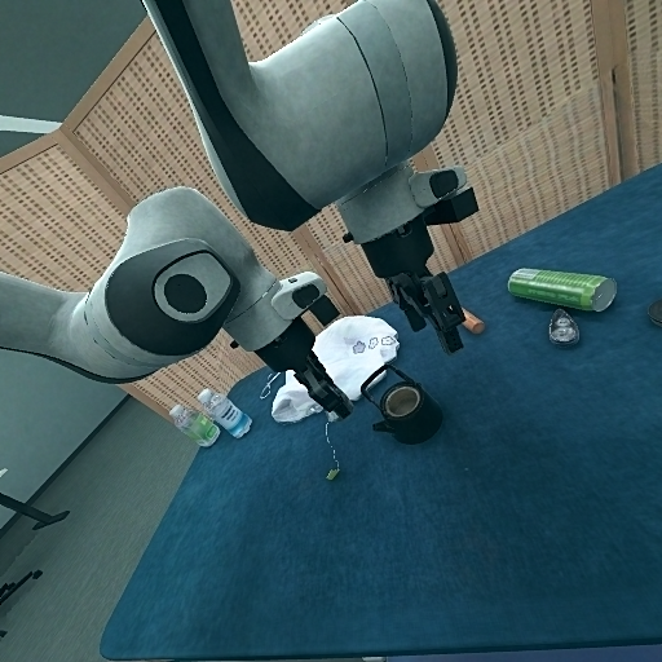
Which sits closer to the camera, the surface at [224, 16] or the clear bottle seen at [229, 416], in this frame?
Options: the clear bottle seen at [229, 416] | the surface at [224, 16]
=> the surface at [224, 16]
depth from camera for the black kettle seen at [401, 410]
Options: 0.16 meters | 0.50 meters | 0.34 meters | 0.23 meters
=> 0.50 meters
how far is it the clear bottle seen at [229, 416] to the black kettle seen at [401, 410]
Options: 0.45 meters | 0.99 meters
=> 0.45 meters
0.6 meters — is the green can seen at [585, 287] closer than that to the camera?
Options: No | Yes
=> Yes
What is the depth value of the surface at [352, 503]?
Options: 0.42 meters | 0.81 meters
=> 0.42 meters
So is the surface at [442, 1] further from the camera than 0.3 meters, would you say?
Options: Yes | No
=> Yes
